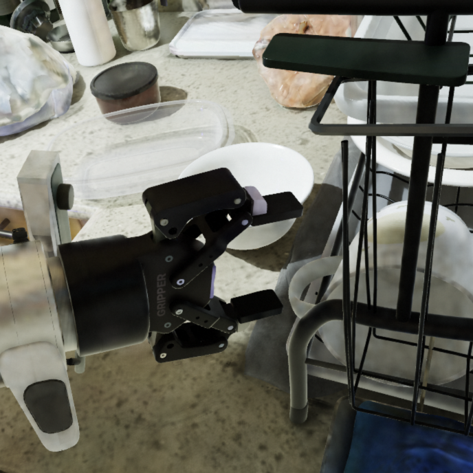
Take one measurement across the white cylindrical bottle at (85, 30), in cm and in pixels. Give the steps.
True size ≈ 7.3 cm
Edge pixels: (69, 35), (108, 24)
Size in the image = √((108 - 69)² + (35 - 24)²) = 41 px
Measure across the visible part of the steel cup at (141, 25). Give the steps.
True size ≈ 8.2 cm
Edge pixels: (114, 25), (159, 25)
Size in the image = 159 - 114 = 45 px
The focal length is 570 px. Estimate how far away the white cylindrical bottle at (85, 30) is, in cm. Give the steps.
Depth = focal length · true size / size in the image = 570 · 7.3 / 41 = 101.5 cm
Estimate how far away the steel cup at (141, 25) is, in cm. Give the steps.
Depth = focal length · true size / size in the image = 570 · 8.2 / 45 = 103.9 cm
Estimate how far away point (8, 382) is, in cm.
32.6
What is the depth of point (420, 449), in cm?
33.5
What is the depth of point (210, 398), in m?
0.497
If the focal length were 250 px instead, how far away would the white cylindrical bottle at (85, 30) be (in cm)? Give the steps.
Depth = focal length · true size / size in the image = 250 · 7.3 / 41 = 44.5 cm
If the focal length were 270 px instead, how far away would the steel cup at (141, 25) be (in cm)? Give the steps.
Depth = focal length · true size / size in the image = 270 · 8.2 / 45 = 49.2 cm
